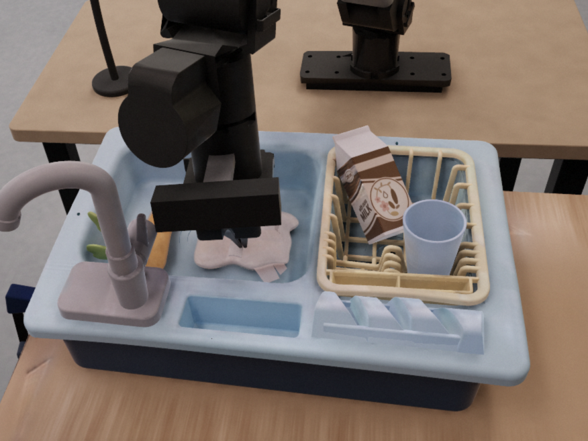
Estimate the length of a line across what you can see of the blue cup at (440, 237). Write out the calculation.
True size: about 4.4 cm
Endpoints: (404, 237), (462, 237)
Apparent size = 462 - 404 = 58 px
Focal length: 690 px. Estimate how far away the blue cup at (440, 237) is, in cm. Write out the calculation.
Depth = focal length * true size / apparent size = 690 * 4.4 / 58 = 52.3 cm
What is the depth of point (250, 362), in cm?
55.4
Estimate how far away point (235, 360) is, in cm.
55.6
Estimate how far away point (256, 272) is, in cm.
64.6
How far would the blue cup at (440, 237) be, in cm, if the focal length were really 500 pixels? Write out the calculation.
Depth = focal length * true size / apparent size = 500 * 4.4 / 58 = 37.9 cm
